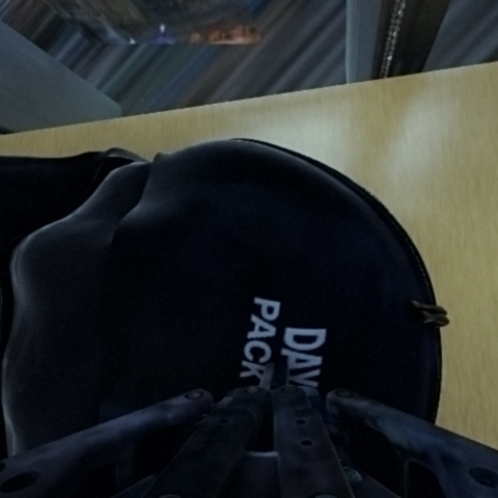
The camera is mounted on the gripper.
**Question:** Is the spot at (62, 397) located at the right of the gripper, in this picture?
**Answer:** no

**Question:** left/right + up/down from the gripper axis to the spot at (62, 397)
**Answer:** 12.9 cm left, then 2.1 cm down

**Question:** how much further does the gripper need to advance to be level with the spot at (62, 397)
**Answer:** roughly 3.2 cm

